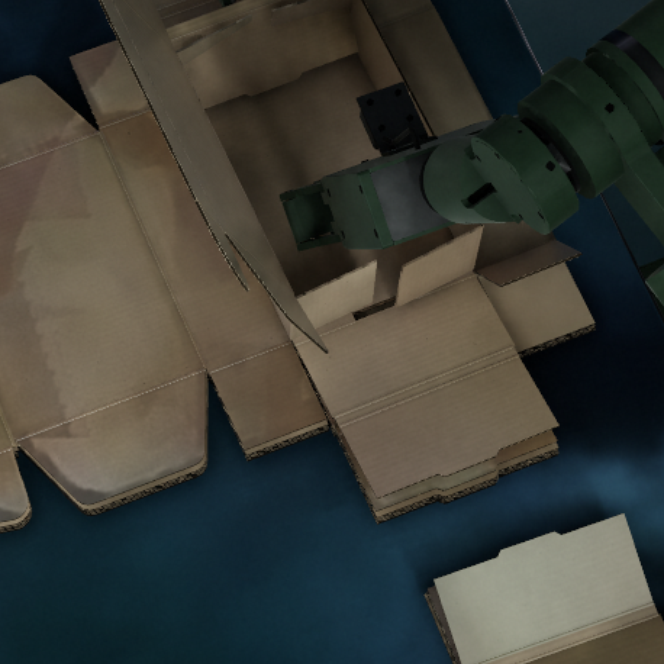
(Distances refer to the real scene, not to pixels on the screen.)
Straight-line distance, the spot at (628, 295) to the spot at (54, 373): 0.33 m.
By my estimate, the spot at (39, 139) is 1.70 m from the camera.
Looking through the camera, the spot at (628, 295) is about 1.68 m away.
